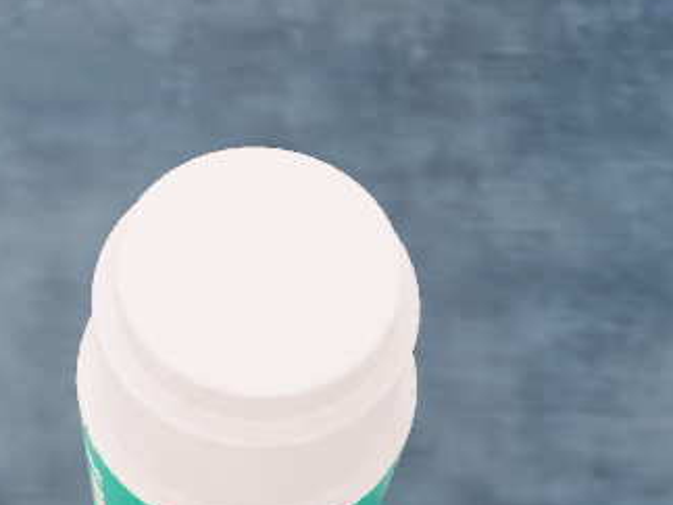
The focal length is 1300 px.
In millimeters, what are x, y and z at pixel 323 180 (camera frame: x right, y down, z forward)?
(-1, -5, 89)

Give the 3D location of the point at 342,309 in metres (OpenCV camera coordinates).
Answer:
(0.000, 0.004, 0.084)

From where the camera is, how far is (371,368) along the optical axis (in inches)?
3.37

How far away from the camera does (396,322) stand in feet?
0.289

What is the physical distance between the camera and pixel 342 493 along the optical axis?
94 millimetres

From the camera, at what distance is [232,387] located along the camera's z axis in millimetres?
80

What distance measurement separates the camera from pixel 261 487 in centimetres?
8.9

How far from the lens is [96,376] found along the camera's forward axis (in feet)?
0.317

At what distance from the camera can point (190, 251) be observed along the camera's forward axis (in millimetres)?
85

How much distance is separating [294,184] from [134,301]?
14 mm

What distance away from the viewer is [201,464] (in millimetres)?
86

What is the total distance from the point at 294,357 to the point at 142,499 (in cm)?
1.9

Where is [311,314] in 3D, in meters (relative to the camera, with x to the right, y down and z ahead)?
(-0.002, 0.004, 0.083)

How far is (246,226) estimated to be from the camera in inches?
3.40
